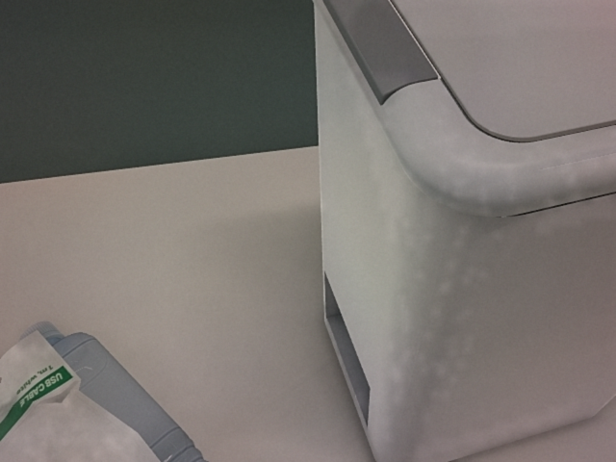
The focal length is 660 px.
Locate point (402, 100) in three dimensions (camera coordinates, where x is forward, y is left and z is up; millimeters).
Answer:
(248, -36, 49)

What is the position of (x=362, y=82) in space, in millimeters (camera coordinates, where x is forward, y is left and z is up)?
(269, -22, 60)

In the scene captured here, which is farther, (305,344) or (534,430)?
(305,344)

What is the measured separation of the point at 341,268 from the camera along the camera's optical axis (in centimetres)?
44.1

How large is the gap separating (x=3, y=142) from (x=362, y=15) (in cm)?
171.7

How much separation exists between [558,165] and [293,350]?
374 millimetres

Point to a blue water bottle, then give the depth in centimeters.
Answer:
(106, 389), 48.2 centimeters

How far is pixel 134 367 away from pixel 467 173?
0.405 m

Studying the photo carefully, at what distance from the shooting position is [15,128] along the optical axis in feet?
5.923

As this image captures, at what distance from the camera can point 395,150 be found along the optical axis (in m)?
0.250

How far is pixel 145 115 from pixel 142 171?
1220 mm

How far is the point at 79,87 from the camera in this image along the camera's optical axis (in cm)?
191.9

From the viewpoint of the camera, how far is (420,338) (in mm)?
329

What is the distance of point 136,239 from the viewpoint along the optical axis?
2.090 feet

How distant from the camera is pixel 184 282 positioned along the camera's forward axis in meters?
0.607

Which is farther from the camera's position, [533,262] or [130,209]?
[130,209]

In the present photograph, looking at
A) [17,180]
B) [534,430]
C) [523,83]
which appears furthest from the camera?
[17,180]

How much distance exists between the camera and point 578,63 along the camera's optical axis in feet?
0.853
